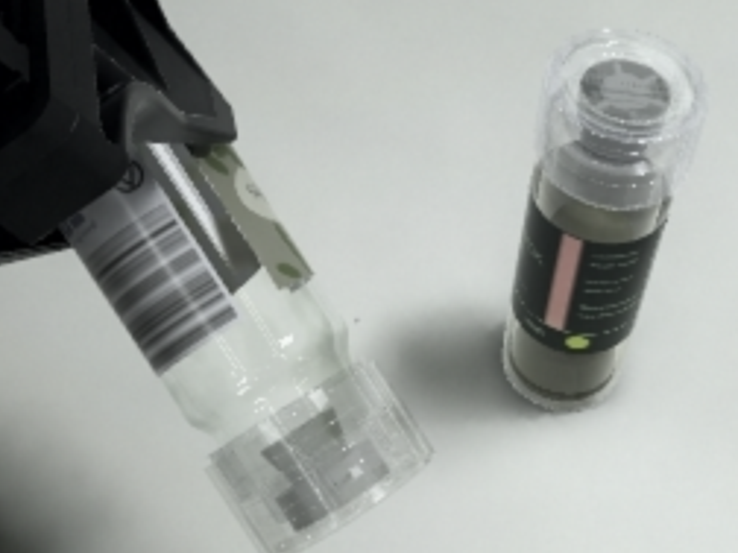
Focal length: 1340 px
[INFO] the clear spice shaker located at (332, 443) range from camera: 297 mm
[INFO] the point at (115, 141) depth from viewpoint: 210 mm
[INFO] depth to the point at (180, 217): 301 mm
[INFO] estimated depth of the point at (106, 256): 306 mm
[INFO] the point at (150, 194) depth (from camera): 301 mm
[INFO] camera range to the point at (540, 288): 416 mm
